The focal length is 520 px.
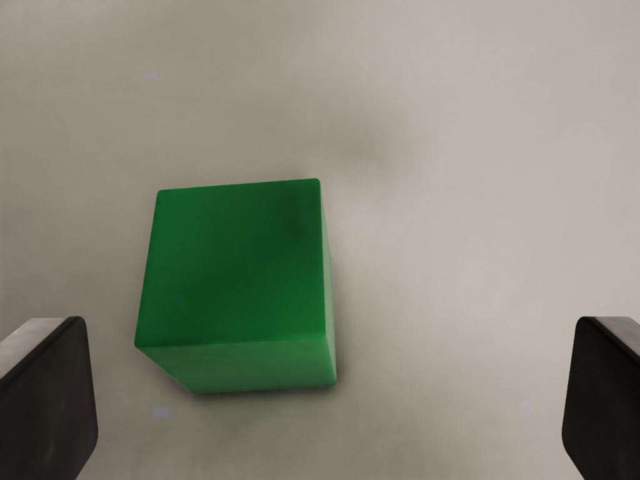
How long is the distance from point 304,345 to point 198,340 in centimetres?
2.7

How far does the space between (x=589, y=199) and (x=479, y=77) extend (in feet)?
0.25

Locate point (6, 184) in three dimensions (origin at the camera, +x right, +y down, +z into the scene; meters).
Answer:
(-0.137, -0.024, 0.230)

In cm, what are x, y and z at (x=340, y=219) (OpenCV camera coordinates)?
(0.8, -0.8, 20.6)

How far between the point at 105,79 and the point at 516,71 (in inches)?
7.72

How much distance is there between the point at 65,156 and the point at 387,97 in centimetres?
14.7

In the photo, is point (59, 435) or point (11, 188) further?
point (11, 188)

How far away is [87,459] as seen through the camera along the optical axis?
76 millimetres

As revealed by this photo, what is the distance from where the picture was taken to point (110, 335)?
19.0 cm

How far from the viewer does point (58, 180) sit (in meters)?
0.23

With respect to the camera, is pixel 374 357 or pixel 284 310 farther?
pixel 374 357

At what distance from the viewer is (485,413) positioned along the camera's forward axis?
165mm

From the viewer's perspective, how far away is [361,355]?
0.18 meters

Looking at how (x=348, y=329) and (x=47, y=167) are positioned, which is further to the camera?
(x=47, y=167)

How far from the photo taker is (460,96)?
0.23 m

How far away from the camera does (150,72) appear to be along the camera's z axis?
25.8 centimetres

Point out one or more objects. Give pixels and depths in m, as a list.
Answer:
- green block (219, 331): 0.133 m

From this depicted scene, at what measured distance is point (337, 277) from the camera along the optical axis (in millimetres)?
194
